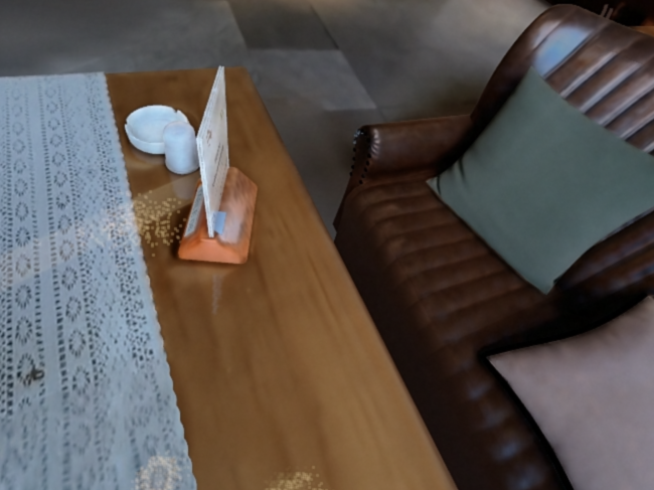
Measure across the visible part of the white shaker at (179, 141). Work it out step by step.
True span: about 7.7 cm
Edges: (178, 120), (183, 174)
Apparent span = sqrt((183 - 178)^2 + (174 - 120)^2) = 54 px
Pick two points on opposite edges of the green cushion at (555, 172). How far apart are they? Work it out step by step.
True span: about 38.9 cm
Edges: (494, 116), (617, 228)
Apparent span = sqrt((617 - 494)^2 + (228 - 116)^2) = 166 px
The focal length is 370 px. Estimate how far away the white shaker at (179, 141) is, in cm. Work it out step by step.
Distance from the camera = focal length * true span / apparent span = 370 * 7.7 / 54 = 52.8 cm
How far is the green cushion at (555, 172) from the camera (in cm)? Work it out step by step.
Distance from the camera = focal length * true span / apparent span = 370 * 38.9 / 166 = 86.7 cm
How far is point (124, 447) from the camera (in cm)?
33.8
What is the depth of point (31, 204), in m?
0.464
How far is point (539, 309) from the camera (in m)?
0.912
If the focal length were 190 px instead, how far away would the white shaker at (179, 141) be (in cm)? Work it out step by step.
Distance from the camera = focal length * true span / apparent span = 190 * 7.7 / 54 = 27.1 cm
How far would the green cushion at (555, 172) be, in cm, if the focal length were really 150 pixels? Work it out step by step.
Distance from the camera = focal length * true span / apparent span = 150 * 38.9 / 166 = 35.2 cm
